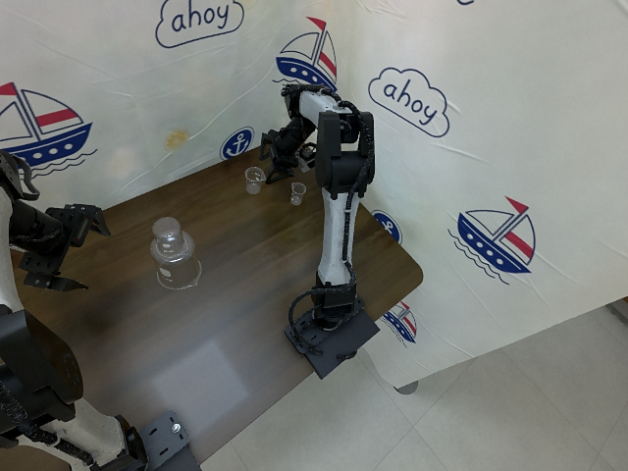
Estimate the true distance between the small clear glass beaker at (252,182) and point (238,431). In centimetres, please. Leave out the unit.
58.2

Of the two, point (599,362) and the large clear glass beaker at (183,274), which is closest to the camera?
large clear glass beaker at (183,274)

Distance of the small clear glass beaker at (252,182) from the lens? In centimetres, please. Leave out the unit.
96.0

